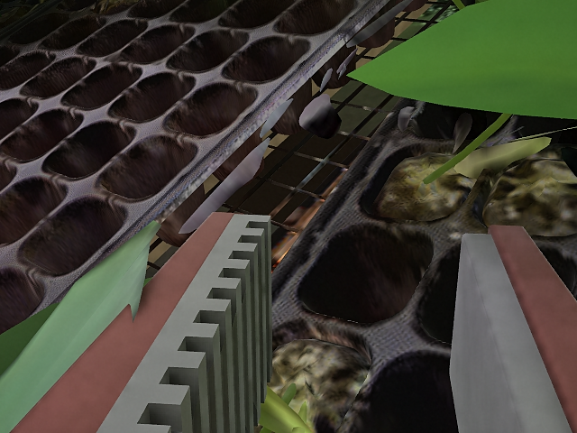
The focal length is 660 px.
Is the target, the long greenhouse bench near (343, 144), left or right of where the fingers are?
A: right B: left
B
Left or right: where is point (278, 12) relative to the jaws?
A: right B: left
B
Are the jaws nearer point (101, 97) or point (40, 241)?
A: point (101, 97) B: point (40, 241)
B
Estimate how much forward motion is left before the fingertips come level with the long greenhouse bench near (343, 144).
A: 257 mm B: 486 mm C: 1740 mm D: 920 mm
A
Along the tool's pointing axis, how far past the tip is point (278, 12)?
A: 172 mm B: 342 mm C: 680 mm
B
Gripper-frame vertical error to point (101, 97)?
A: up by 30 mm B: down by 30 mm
B
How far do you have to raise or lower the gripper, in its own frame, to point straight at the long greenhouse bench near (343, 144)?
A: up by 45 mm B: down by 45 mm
B
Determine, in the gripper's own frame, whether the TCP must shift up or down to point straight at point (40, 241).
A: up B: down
B
